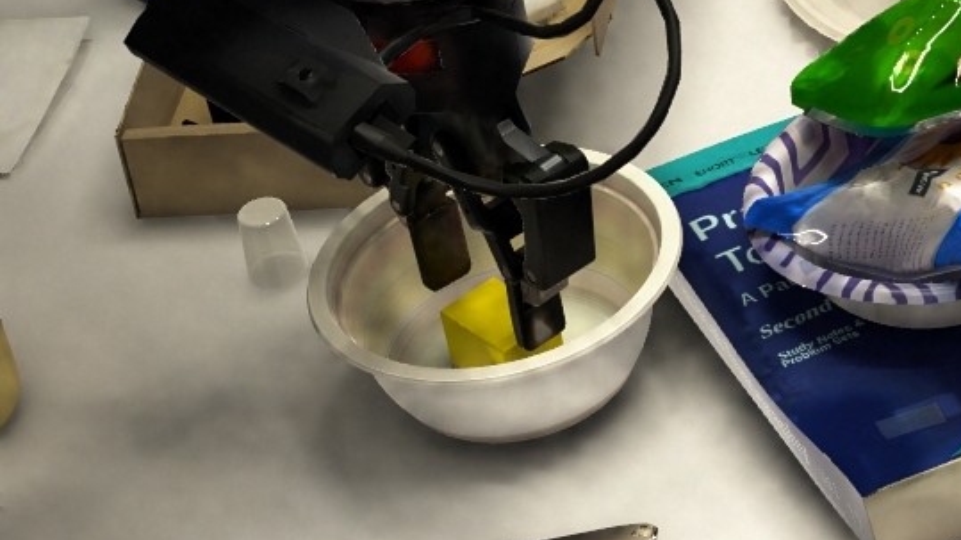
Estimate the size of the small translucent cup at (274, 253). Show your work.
Real size ≈ 3.9 cm
Edge pixels: (263, 197), (281, 286)
Size in pixels = √((281 − 263)² + (286 − 197)²) = 91 px
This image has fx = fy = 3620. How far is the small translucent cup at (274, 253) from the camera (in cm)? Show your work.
Distance from the camera = focal length × real size / size in pixels = 3620 × 3.9 / 91 = 155.1 cm
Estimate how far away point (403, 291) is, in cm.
152.8
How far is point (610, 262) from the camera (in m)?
1.525
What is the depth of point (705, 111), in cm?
163.7
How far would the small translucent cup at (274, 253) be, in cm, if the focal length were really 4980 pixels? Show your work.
Distance from the camera = focal length × real size / size in pixels = 4980 × 3.9 / 91 = 213.4 cm
